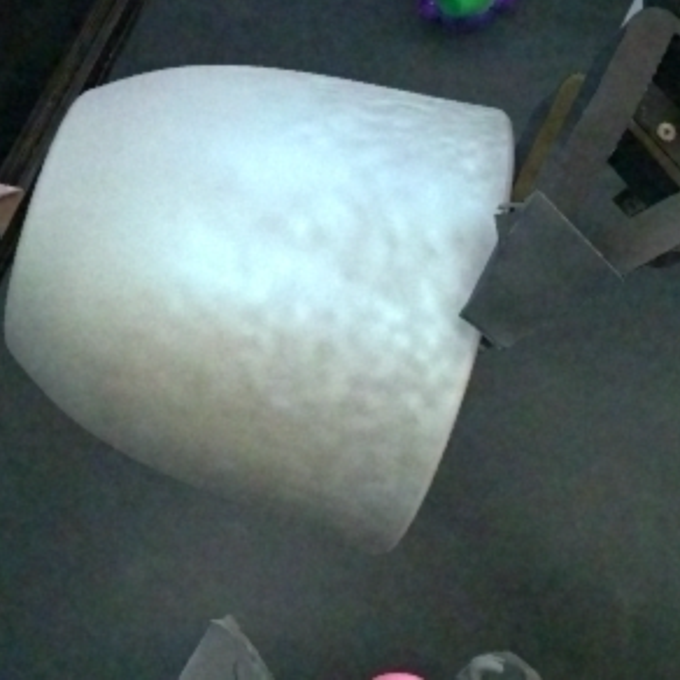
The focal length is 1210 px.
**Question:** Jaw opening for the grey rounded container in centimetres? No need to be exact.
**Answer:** Around 11 cm.

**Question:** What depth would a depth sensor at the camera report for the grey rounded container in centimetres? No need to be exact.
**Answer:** Around 27 cm.

